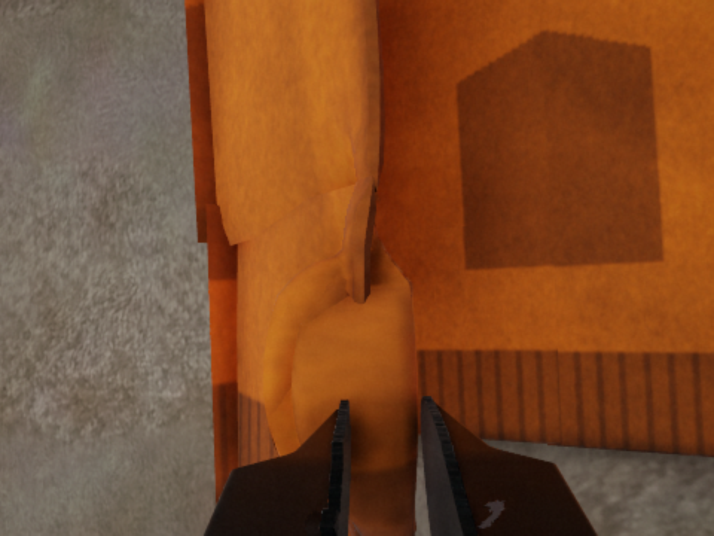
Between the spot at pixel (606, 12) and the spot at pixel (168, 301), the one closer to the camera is the spot at pixel (606, 12).
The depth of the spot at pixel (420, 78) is 218 mm.
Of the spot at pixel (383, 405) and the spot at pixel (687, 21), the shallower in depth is the spot at pixel (383, 405).
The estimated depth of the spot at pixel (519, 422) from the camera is 201 mm.
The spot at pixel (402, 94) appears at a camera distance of 221 mm.
